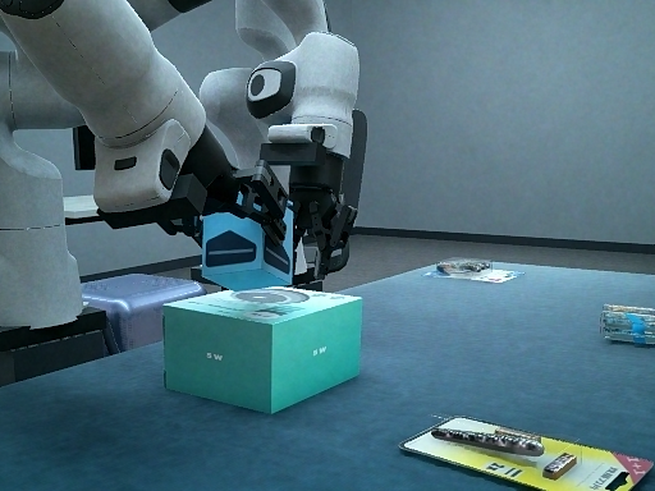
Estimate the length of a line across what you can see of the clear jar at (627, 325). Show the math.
Real size ≈ 4.7 cm
Endpoints: (626, 341), (629, 305)
Apparent size = sqrt((629 - 626)^2 + (341 - 305)^2) = 36 px
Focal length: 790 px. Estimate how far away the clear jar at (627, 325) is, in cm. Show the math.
Distance from the camera = focal length * real size / apparent size = 790 * 4.7 / 36 = 103.1 cm
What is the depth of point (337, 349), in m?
0.882
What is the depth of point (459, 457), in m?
0.673
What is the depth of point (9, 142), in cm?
110.2
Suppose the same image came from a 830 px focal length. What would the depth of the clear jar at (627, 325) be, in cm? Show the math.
Distance from the camera = focal length * real size / apparent size = 830 * 4.7 / 36 = 108.4 cm
